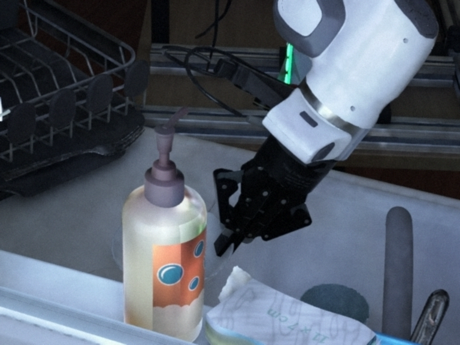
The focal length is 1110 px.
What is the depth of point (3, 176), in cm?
143.6
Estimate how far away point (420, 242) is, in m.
1.431
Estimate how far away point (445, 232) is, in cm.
141.1
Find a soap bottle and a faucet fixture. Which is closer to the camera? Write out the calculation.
Soap bottle: pixel (152, 287), depth ≈ 79.6 cm
Faucet fixture: pixel (431, 310), depth ≈ 99.9 cm
Compare the depths: 79.6 < 99.9
Answer: soap bottle
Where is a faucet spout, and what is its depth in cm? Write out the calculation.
Pixel: (401, 249)
Edges: (384, 272), (413, 273)
Apparent size = √((413 - 384)² + (273 - 272)²) = 29 px
Physical size ≈ 2.9 cm
Depth = focal length × physical size / apparent size = 1110 × 2.9 / 29 = 111.0 cm
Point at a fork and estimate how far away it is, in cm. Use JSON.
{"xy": [24, 171], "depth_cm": 144.3}
